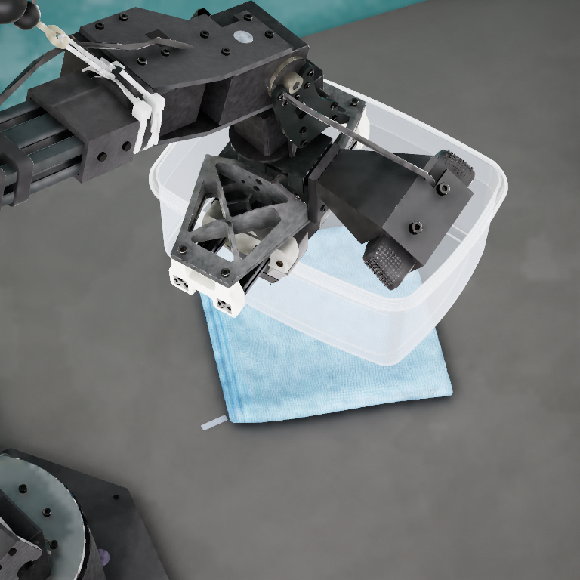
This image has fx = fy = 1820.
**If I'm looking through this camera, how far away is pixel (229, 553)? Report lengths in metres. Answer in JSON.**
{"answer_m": 1.19}

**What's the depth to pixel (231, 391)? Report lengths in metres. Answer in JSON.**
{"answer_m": 1.25}

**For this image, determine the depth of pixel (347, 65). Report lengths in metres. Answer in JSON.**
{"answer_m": 1.43}

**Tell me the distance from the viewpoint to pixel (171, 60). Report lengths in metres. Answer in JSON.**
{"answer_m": 0.91}

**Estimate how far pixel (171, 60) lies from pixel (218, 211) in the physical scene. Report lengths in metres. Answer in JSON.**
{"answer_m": 0.18}

